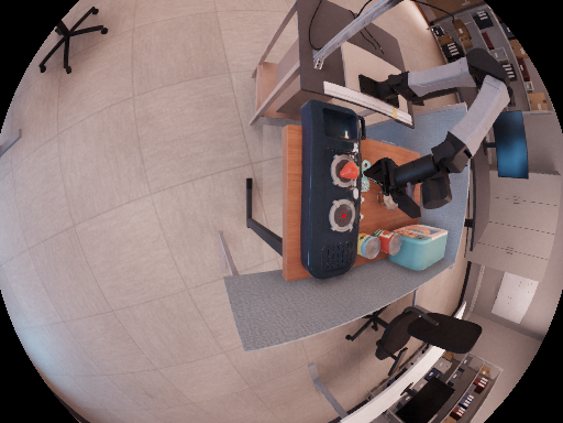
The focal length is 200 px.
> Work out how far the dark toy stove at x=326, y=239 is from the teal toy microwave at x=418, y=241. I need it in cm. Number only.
30.6
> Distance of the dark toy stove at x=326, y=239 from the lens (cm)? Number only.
47.5
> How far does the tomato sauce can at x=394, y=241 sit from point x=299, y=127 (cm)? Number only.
42.6
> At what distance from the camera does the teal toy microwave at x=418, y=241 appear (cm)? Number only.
50.4
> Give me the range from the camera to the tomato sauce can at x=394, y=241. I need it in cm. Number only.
53.8
